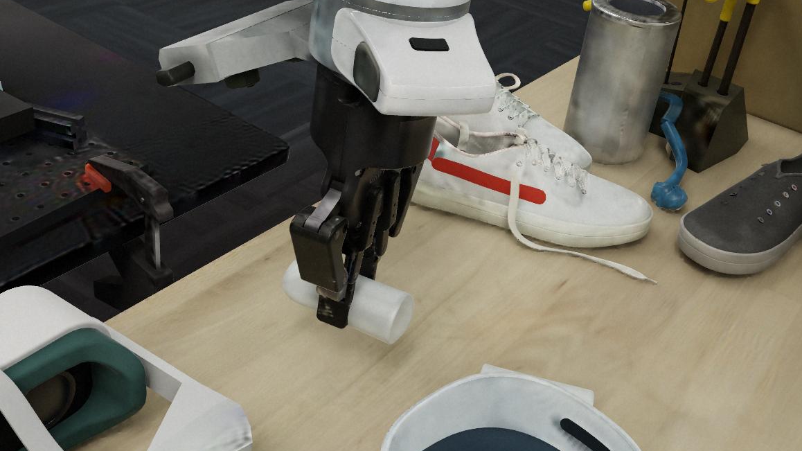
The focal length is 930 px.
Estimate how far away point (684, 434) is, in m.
0.663
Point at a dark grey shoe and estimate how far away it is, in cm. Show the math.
Pixel: (753, 208)
Edge pixels: (751, 174), (796, 243)
Apparent size = √((796 - 751)² + (243 - 174)²) = 82 px
Real size ≈ 7.9 cm
Distance from the camera = focal length · real size / apparent size = 930 · 7.9 / 82 = 89.6 cm
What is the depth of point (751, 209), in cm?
85.6
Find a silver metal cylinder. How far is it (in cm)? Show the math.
Pixel: (608, 89)
Edge pixels: (577, 68), (661, 87)
Apparent size = √((661 - 577)² + (87 - 68)²) = 86 px
Real size ≈ 8.8 cm
Distance from the camera = focal length · real size / apparent size = 930 · 8.8 / 86 = 95.2 cm
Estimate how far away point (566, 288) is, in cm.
78.9
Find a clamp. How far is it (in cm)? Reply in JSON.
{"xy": [153, 275], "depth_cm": 82.5}
